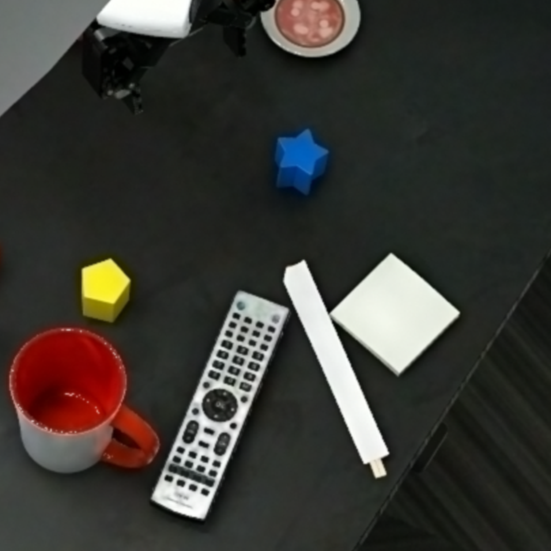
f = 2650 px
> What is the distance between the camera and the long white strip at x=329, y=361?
2.20 m
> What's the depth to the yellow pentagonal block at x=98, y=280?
2.18 m
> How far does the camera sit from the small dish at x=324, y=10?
2.34 m
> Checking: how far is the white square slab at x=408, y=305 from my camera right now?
2.22 m
